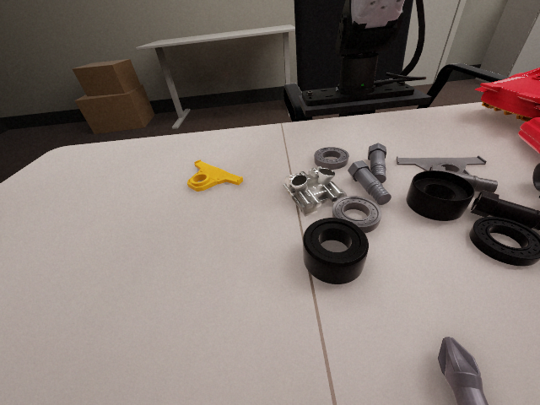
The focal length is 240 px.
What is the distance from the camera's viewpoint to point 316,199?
22.0 centimetres

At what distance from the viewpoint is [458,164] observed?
0.26m

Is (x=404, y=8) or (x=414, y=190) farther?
(x=404, y=8)

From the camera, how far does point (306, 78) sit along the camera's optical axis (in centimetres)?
92.1

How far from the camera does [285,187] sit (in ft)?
0.82

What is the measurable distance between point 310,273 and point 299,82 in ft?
3.06

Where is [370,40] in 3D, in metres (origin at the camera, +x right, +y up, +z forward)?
(0.158, 0.252, 0.369)

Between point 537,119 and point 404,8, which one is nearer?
point 537,119

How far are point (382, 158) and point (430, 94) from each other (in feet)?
2.69

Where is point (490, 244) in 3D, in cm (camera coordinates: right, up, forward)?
(15.7, -3.0, 16.8)

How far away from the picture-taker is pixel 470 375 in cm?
10.4

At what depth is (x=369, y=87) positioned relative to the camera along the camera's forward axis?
0.43 metres

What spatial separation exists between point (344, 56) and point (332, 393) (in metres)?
0.47

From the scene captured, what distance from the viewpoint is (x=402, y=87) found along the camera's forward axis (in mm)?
443

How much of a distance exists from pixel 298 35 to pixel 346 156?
2.610 feet

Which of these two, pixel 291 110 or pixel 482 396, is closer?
pixel 482 396

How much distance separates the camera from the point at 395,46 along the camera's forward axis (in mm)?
883
